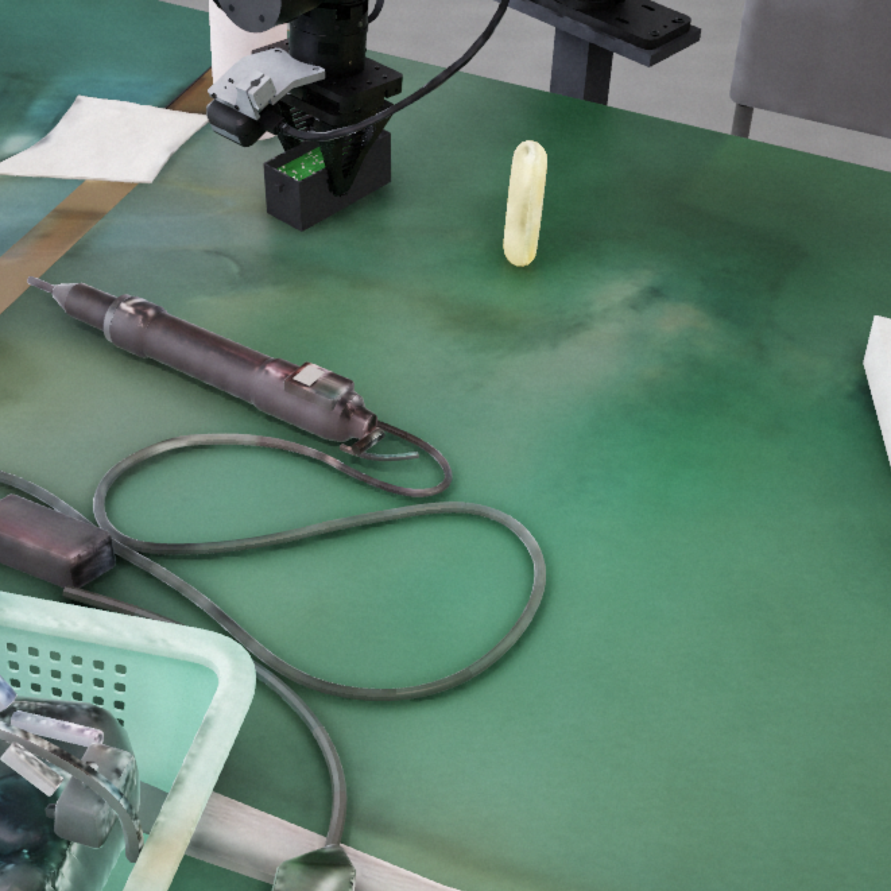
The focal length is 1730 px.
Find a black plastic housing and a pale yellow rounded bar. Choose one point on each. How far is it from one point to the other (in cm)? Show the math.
Black plastic housing: at (289, 206), depth ≈ 132.5 cm
Pale yellow rounded bar: at (526, 204), depth ≈ 126.3 cm
Gap in the image plane ≈ 18.0 cm
Depth gap = 132.5 - 126.3 = 6.2 cm
Straight-line distance = sqrt(gap in the image plane^2 + depth gap^2) = sqrt(18.0^2 + 6.2^2) = 19.0 cm
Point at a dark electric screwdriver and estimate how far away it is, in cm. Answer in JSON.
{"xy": [190, 348], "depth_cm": 116.1}
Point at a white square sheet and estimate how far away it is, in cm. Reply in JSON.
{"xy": [108, 132], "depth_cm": 142.4}
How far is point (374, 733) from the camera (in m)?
0.954
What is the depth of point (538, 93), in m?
1.522
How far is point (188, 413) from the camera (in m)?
1.158
